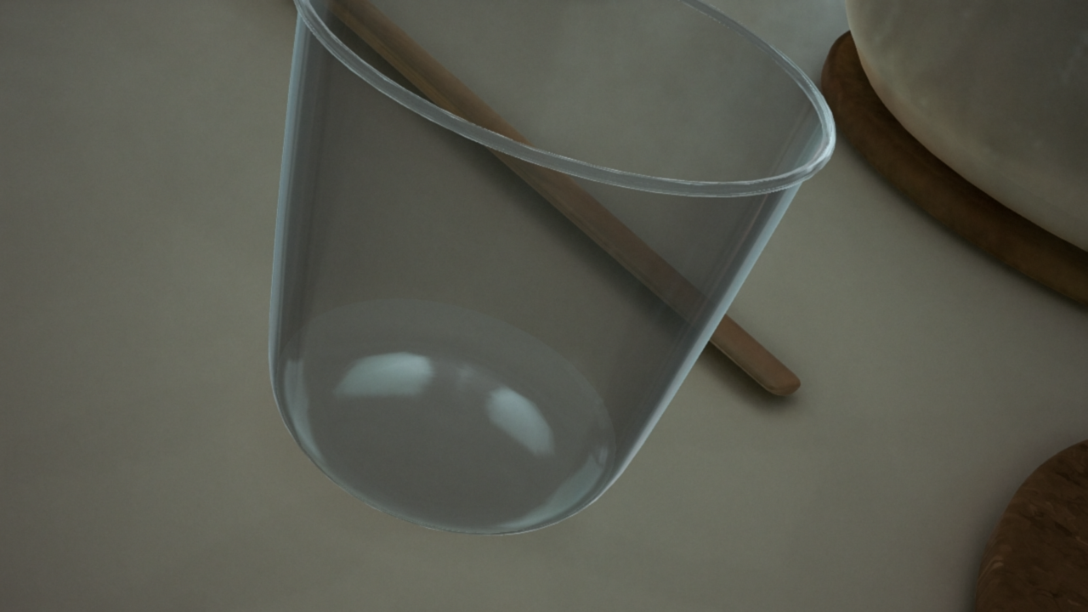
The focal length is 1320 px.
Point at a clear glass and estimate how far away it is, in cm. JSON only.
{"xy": [533, 212], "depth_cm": 15.4}
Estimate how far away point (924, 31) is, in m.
0.330
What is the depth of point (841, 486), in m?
0.238
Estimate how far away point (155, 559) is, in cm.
17.7
